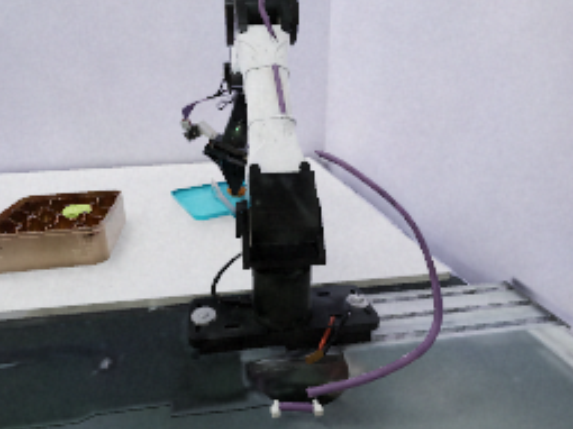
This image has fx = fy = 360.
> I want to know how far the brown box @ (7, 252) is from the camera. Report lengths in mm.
It's roughly 472 millimetres from the lens.
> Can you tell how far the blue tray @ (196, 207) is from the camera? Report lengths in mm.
Depth: 727 millimetres.
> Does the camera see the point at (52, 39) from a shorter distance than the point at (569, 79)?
no
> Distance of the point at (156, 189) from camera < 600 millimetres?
no
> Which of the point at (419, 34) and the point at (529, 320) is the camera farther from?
The point at (419, 34) is the more distant one.
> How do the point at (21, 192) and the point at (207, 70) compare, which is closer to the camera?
Should be the point at (21, 192).
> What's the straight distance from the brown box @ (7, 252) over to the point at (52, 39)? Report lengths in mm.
About 712 millimetres apart.
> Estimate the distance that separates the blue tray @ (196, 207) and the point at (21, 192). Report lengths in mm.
I'd say 487 millimetres.
